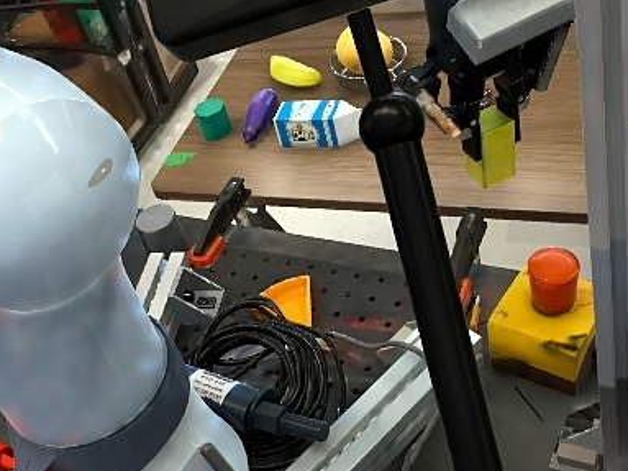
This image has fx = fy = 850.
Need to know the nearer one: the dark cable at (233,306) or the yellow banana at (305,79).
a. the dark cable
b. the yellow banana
a

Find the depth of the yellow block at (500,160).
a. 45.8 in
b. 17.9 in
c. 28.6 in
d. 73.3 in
c

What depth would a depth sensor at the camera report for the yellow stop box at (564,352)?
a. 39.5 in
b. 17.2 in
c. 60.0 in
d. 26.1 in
d

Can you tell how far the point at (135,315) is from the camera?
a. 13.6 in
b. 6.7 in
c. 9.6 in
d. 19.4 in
d

